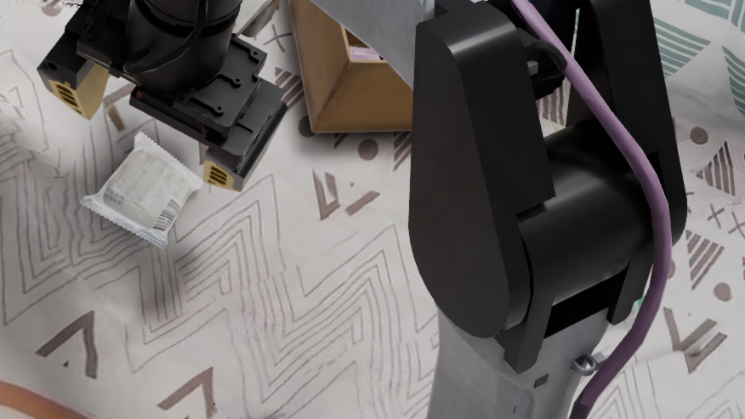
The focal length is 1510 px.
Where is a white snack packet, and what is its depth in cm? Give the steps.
Pixel: (145, 183)
Endpoints: (115, 170), (176, 218)
Size in pixels = √((176 − 115)² + (218 − 170)²) = 78 px
Real size ≈ 5.1 cm
Depth = focal length × real size / size in pixels = 1510 × 5.1 / 78 = 98.7 cm
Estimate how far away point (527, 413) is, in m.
0.64
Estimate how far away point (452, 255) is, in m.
0.58
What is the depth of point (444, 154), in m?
0.55
